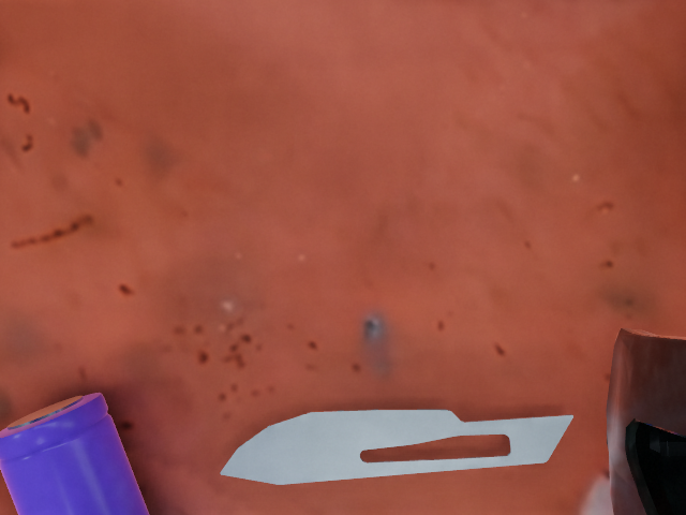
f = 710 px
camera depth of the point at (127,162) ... 0.121m
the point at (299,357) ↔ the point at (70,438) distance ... 0.038m
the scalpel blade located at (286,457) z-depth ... 0.121m
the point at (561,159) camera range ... 0.118m
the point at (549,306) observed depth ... 0.120m
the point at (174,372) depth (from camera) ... 0.123m
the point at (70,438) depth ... 0.109m
